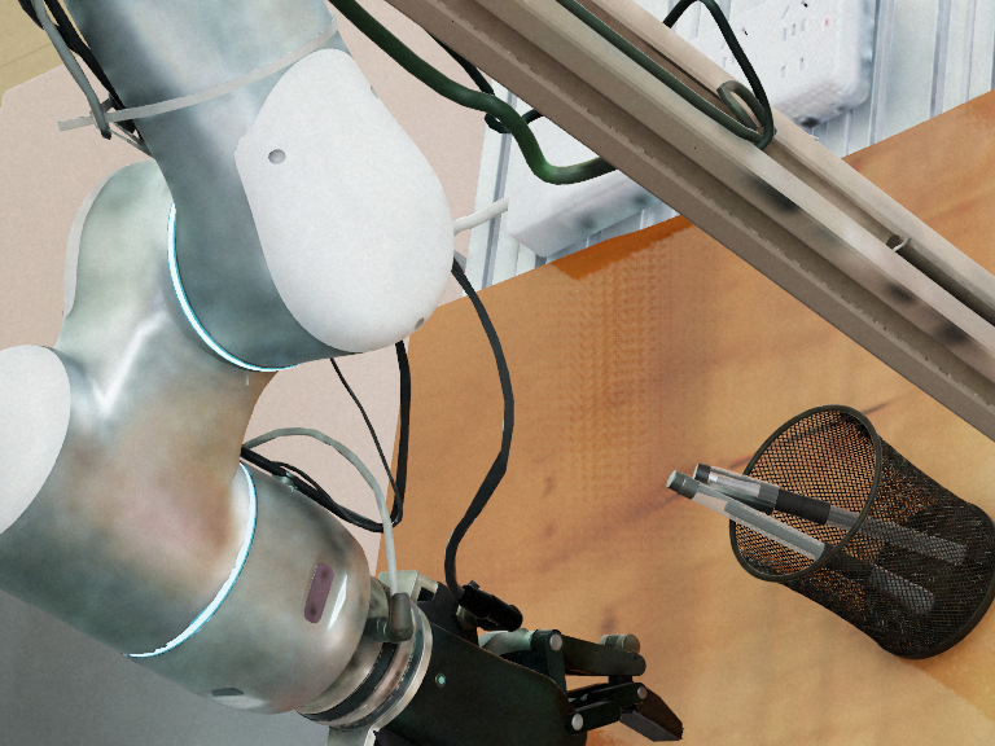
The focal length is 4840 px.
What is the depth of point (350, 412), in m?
2.824
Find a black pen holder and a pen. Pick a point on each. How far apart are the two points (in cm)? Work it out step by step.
Black pen holder: at (960, 583), depth ≈ 231.9 cm
Pen: at (768, 499), depth ≈ 229.1 cm
Gap in the image plane ≈ 10.1 cm
Depth gap = 231.9 - 229.1 = 2.8 cm
Distance = √(gap in the image plane² + depth gap²) = √(10.1² + 2.8²) = 10.5 cm
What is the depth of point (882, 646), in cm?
232.8
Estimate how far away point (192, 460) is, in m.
2.058
